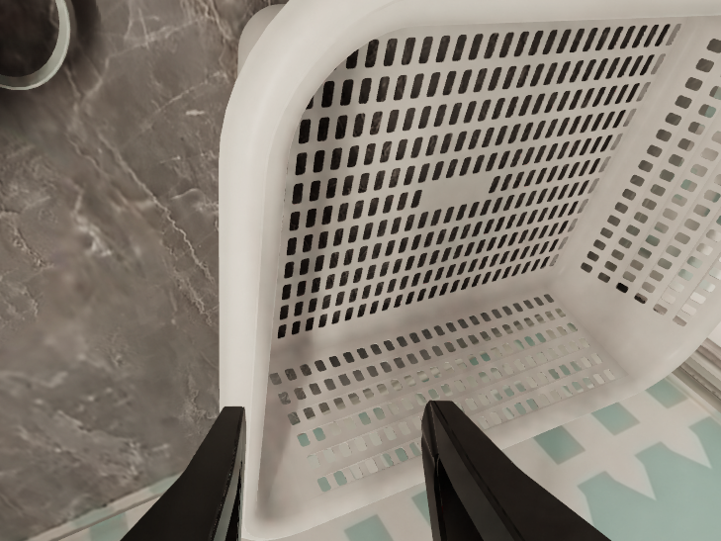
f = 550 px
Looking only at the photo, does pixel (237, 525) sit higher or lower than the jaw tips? lower
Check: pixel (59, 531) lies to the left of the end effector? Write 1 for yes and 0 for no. 1
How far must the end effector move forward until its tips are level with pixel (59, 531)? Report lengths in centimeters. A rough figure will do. 13 centimeters
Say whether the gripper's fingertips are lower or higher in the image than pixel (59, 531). higher
